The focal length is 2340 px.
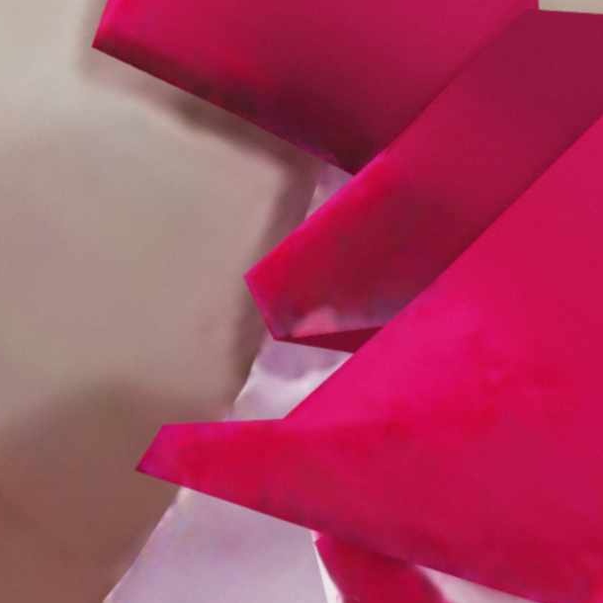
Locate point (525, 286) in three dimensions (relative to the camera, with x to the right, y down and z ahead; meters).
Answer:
(0.084, -0.006, 0.882)

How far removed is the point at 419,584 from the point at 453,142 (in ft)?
0.593

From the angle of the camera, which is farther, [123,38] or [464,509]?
[123,38]

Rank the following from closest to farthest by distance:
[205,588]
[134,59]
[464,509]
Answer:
[464,509] < [205,588] < [134,59]

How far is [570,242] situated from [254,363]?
0.140 metres

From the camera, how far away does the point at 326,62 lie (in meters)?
0.954

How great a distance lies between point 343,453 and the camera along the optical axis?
856mm

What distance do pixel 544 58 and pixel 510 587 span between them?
0.229 meters

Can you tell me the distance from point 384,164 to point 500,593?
7.17 inches

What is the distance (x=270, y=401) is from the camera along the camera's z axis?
3.063 ft

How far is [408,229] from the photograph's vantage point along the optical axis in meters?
0.919

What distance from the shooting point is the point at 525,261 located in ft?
2.912

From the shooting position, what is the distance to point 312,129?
0.946 m

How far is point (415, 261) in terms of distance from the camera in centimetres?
91.4

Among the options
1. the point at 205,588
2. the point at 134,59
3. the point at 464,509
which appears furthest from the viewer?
the point at 134,59

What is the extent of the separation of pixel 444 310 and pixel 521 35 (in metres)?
0.138

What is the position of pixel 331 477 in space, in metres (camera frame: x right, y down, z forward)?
(0.011, 0.064, 0.853)

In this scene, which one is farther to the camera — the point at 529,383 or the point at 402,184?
the point at 402,184

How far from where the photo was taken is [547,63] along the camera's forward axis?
94.6 centimetres

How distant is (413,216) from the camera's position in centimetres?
92.1

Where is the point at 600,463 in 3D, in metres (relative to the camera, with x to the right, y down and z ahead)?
(0.108, 0.058, 0.850)

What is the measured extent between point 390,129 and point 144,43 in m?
0.110
